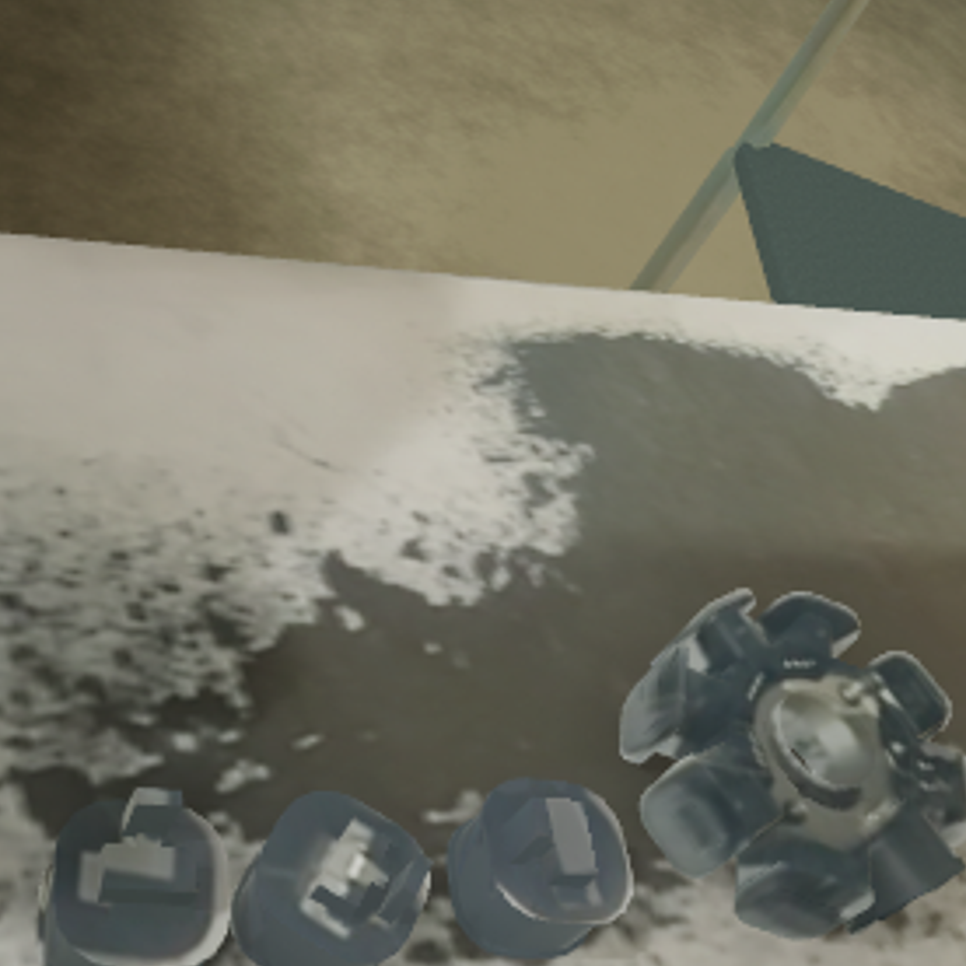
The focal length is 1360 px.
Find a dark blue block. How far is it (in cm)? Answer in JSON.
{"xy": [113, 946], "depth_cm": 22.9}
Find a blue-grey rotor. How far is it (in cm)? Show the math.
Pixel: (859, 869)
Opposite edges: (668, 647), (934, 891)
Size in pixels = sqrt((934 - 668)^2 + (891 - 647)^2) = 361 px
True size: about 7.5 cm
Distance from the camera = focal length * true size / size in pixels = 1360 * 7.5 / 361 = 28.3 cm
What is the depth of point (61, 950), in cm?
23.4
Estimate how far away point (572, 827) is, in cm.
26.6
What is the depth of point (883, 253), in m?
1.031
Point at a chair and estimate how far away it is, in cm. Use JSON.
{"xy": [824, 250], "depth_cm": 100.5}
